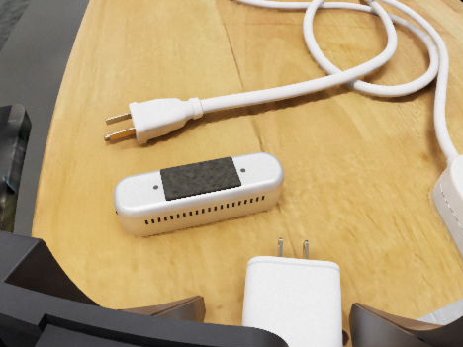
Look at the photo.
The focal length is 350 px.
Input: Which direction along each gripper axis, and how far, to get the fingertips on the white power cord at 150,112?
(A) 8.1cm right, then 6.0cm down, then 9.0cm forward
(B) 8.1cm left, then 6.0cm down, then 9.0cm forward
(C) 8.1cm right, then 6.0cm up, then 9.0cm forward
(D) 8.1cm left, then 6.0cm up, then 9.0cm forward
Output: D
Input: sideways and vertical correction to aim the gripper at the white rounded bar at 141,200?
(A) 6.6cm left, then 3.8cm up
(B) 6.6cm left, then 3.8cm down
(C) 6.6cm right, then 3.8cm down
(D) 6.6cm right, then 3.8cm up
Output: A
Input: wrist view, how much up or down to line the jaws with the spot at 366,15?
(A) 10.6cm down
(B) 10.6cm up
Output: B
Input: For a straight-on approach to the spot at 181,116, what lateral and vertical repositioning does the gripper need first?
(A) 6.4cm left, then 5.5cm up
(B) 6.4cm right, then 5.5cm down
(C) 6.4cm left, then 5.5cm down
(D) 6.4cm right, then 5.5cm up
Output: A
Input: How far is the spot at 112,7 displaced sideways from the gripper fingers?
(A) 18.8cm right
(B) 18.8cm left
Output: B
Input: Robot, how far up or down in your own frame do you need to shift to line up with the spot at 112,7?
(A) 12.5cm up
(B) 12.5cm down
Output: A
